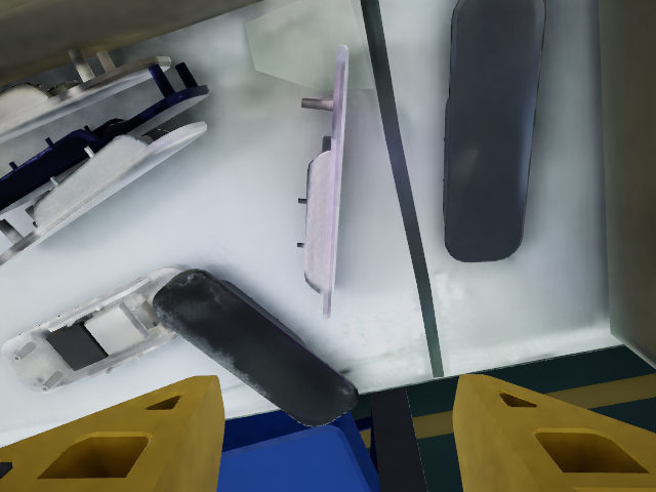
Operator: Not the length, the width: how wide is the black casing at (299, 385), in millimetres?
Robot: 32 mm.
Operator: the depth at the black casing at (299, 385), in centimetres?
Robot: 20.1 cm.
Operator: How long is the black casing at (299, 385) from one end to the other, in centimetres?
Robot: 10.0 cm.
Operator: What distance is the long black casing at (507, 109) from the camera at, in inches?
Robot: 6.1 in.
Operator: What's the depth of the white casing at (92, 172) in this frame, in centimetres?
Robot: 14.8 cm.
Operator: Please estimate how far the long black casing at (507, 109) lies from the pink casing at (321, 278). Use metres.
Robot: 0.090 m.
